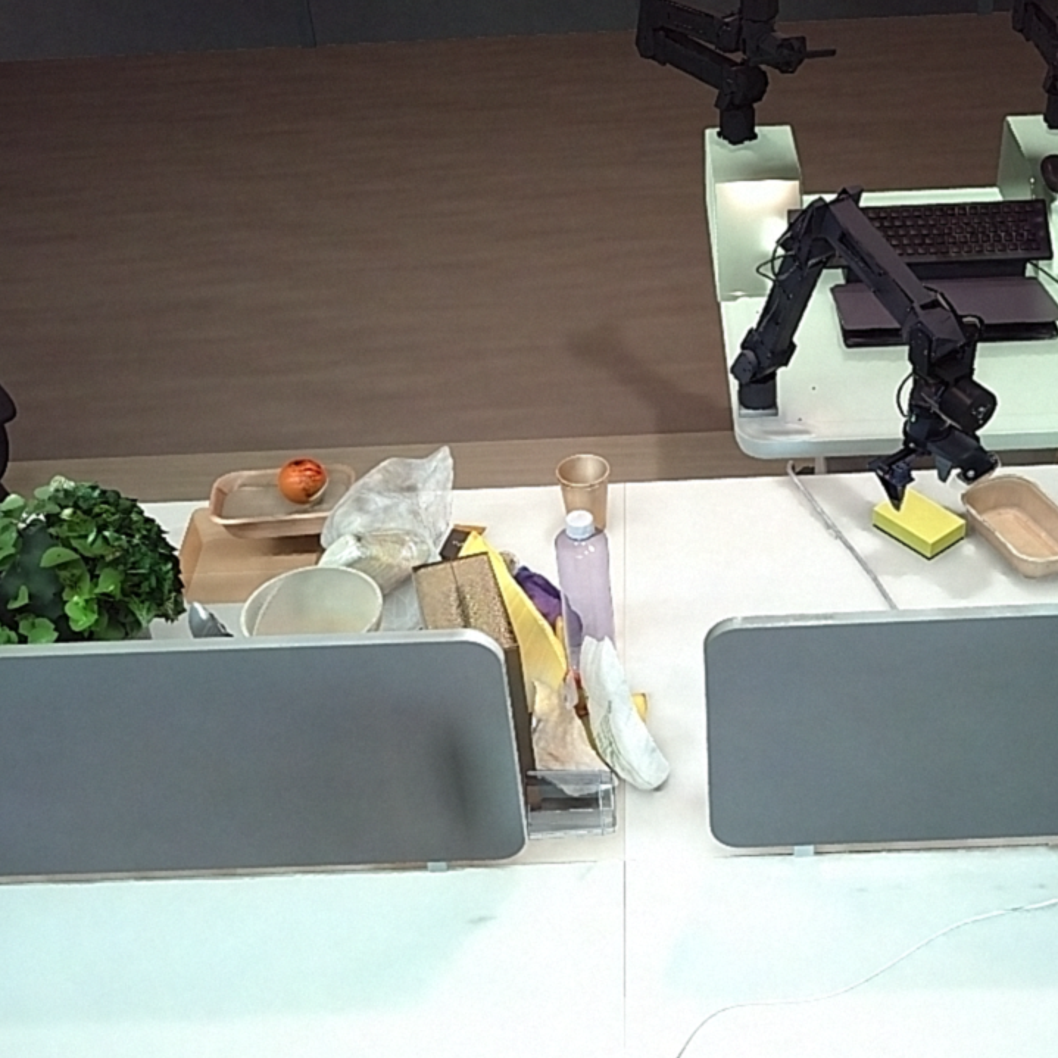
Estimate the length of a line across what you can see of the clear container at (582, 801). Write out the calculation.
Real size ~ 9.9 cm
Opposite edges: (526, 805), (616, 800)
Size in the image = sqrt((616 - 526)**2 + (805 - 800)**2) = 90 px
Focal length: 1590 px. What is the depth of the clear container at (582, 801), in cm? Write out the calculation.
Depth = focal length * real size / size in the image = 1590 * 9.9 / 90 = 174.9 cm
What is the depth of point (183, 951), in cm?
169.8
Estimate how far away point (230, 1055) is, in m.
1.595
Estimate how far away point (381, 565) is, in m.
1.971
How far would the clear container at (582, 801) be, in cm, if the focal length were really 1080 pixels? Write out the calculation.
Depth = focal length * real size / size in the image = 1080 * 9.9 / 90 = 118.8 cm
